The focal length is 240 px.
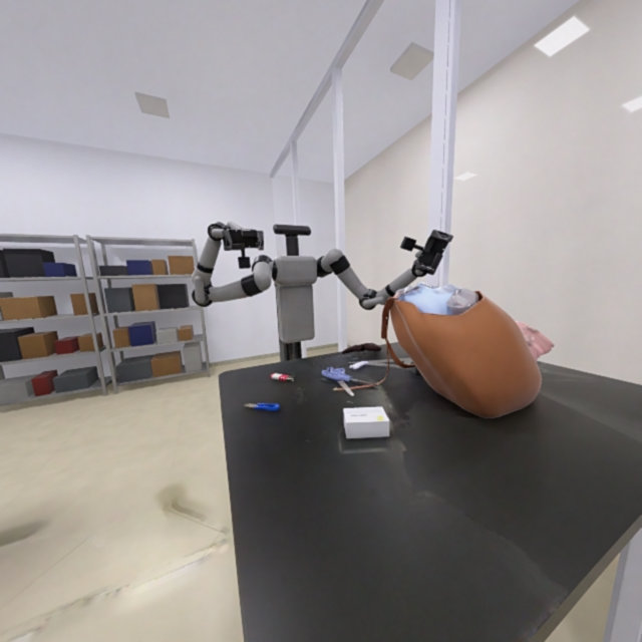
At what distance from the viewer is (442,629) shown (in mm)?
208

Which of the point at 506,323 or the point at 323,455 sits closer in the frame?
the point at 323,455

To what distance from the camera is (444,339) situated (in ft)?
1.60

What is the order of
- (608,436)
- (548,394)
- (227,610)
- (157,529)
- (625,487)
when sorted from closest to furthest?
(625,487), (608,436), (548,394), (227,610), (157,529)

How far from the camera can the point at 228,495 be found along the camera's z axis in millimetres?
1433

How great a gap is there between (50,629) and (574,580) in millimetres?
1653

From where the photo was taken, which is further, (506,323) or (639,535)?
(639,535)

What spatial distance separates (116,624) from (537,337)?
176.7 cm

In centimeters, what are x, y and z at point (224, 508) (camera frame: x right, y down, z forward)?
(-53.8, 104.0, 135.0)

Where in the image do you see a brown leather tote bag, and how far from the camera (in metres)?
(442, 346), 0.493 metres

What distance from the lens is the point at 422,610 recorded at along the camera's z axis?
8.68 inches

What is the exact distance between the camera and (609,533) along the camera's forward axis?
28.0cm

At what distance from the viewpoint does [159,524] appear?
1.27 meters

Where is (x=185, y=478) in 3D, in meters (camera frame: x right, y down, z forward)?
(-0.875, 1.018, 1.565)

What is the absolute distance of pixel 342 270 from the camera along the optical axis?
3.695 ft

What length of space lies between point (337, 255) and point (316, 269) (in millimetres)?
122

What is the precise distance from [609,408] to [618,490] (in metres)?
0.30

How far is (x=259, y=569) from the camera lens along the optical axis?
25.7 centimetres
